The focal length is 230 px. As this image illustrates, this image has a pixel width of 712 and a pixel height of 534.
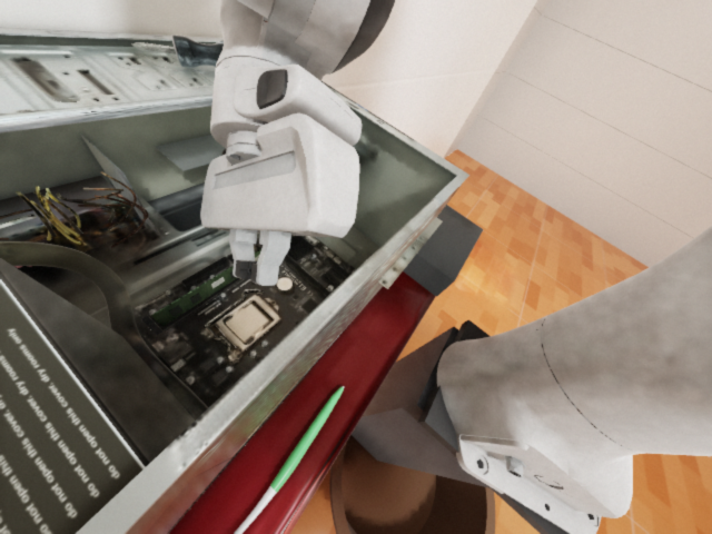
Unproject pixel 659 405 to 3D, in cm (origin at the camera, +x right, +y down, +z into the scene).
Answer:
(17.8, 8.1, 13.6)

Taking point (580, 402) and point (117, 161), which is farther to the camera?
point (117, 161)

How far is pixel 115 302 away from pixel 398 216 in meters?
0.33

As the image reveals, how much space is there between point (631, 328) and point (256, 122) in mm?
286

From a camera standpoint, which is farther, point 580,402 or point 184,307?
point 184,307

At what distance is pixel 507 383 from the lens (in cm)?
22.0

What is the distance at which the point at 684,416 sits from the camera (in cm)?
12.9

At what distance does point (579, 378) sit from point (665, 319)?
6.4 cm

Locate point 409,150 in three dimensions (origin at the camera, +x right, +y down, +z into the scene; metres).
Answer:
(0.066, -0.141, 0.282)

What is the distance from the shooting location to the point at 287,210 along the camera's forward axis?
0.516ft

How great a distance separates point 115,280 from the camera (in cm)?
21.7

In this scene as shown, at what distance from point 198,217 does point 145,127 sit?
0.12 meters

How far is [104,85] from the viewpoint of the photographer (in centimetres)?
19.6

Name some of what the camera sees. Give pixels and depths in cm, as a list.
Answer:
- green ram module (181, 307): 23.8 cm
- black screwdriver (195, 52): 23.4 cm

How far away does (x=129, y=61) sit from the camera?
224mm

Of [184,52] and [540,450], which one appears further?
[184,52]

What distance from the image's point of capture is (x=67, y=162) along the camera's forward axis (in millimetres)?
256

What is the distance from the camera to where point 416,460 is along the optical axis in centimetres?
41.4
